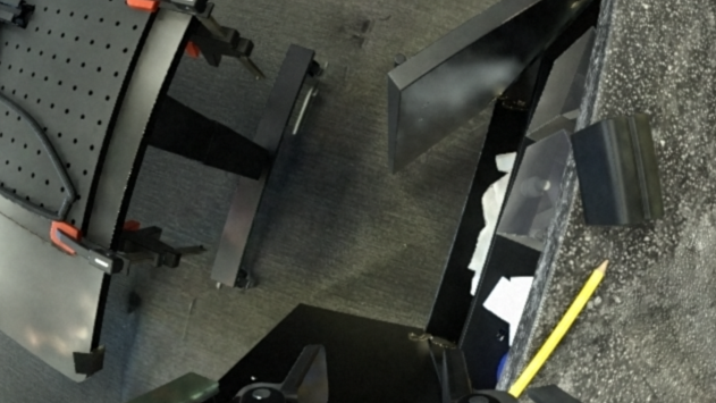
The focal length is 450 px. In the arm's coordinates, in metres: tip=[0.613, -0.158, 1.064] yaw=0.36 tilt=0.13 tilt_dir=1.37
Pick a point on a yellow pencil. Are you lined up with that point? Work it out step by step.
Yellow pencil: pixel (571, 313)
Spot straight below the gripper: (388, 238)
Error right in the image ≈ 0.135 m
Error up in the image ≈ -0.018 m
Image right, in the arm's axes = (cos(yaw), sin(yaw)) = (cos(0.36), sin(0.36)) = (0.936, 0.352)
Image up, in the arm's axes = (-sin(yaw), cos(yaw)) = (-0.352, 0.936)
Move = error right × image right + error up × image up = 0.135 × (0.936, 0.352) + (-0.018) × (-0.352, 0.936) = (0.133, 0.031) m
New position = tip + move = (0.613, -0.158) + (0.133, 0.031) = (0.746, -0.127) m
Distance to move = √(0.133² + 0.031²) = 0.137 m
Lined up (within 0.02 m)? 0.137 ≥ 0.02, so no
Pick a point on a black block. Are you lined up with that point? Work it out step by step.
Black block: pixel (626, 151)
Spot straight below the gripper: (388, 238)
Error right in the image ≈ 0.153 m
Error up in the image ≈ 0.095 m
Image right, in the arm's axes = (cos(yaw), sin(yaw)) = (cos(0.36), sin(0.36)) = (0.936, 0.352)
Image up, in the arm's axes = (-sin(yaw), cos(yaw)) = (-0.352, 0.936)
Move = error right × image right + error up × image up = 0.153 × (0.936, 0.352) + 0.095 × (-0.352, 0.936) = (0.110, 0.143) m
New position = tip + move = (0.613, -0.158) + (0.110, 0.143) = (0.723, -0.015) m
Distance to move = √(0.110² + 0.143²) = 0.180 m
Lined up (within 0.02 m)? 0.180 ≥ 0.02, so no
